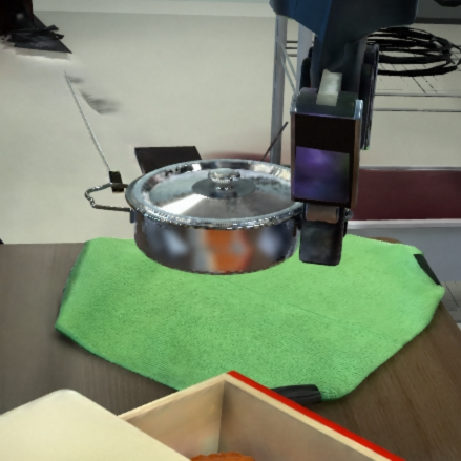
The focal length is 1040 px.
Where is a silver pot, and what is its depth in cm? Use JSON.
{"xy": [158, 232], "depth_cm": 52.8}
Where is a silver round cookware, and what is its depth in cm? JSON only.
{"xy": [264, 183], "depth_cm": 56.9}
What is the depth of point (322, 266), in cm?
86.2
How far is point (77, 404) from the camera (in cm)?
45.4
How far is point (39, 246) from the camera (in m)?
0.875
